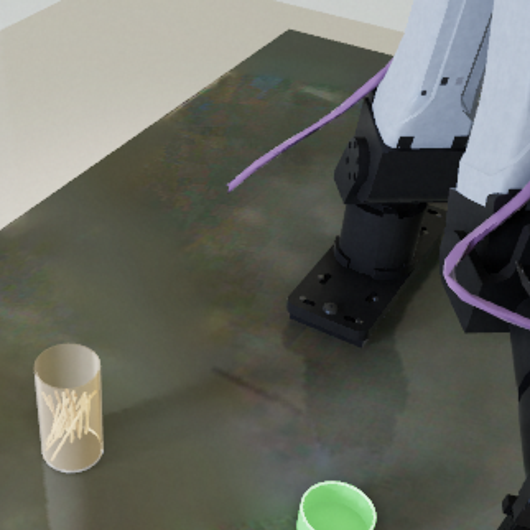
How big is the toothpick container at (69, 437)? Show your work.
Real size ≈ 8.7 cm
Edge pixels: (67, 344), (71, 472)
Size in pixels = √((71 - 67)² + (472 - 344)²) = 128 px
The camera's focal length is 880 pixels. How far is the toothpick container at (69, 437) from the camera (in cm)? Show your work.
Distance = focal length × real size / size in pixels = 880 × 8.7 / 128 = 59.8 cm
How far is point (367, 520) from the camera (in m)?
0.553
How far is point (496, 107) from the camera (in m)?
0.449
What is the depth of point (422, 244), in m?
0.755
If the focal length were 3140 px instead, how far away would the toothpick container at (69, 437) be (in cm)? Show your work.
Distance = focal length × real size / size in pixels = 3140 × 8.7 / 128 = 213.4 cm
